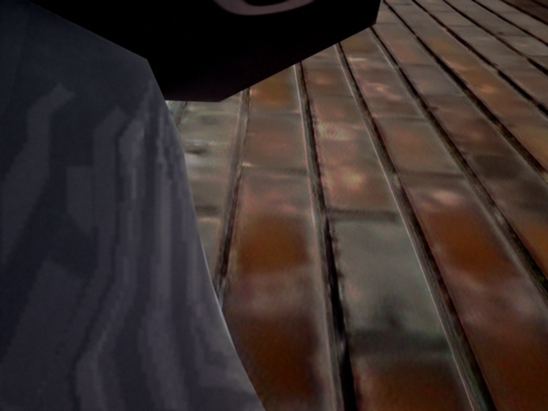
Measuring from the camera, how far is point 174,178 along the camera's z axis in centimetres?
9.4

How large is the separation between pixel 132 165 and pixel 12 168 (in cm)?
1.6

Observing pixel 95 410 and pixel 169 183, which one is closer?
pixel 95 410

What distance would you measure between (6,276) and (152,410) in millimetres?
25

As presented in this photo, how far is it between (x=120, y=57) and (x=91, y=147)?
0.020 m

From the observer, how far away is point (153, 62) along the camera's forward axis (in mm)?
154

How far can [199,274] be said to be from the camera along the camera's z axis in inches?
3.79

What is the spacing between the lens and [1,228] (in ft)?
0.242

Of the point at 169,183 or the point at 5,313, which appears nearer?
the point at 5,313

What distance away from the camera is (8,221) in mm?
74

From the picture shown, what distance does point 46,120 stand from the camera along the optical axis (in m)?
0.083

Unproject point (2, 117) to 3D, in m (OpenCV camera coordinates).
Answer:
(-0.037, -0.012, 0.080)

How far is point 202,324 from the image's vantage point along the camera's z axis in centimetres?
9.3

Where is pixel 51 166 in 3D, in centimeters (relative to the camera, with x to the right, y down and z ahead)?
(-3.0, -0.5, 8.0)

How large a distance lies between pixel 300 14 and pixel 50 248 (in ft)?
0.257

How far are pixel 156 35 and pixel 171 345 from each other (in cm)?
8.4

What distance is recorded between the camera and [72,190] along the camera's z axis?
0.080 meters

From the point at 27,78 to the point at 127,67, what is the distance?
0.016 m

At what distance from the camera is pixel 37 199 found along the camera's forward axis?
0.254ft

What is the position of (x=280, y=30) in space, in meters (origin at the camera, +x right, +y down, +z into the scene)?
(0.001, -0.041, 0.137)
